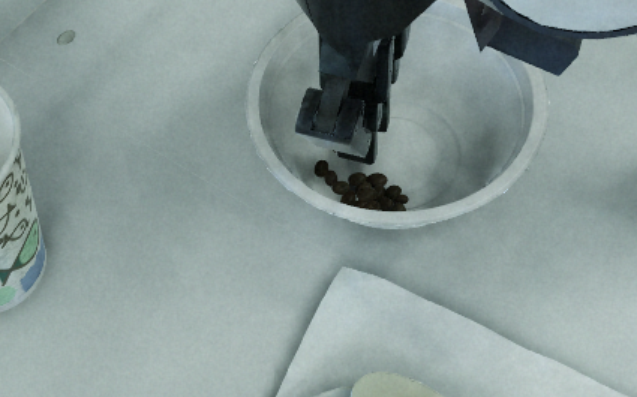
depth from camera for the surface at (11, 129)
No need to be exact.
50 cm.

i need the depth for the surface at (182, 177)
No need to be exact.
59 cm.

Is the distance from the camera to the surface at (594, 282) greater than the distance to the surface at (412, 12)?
Yes.

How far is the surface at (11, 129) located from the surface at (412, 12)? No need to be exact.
20 cm.

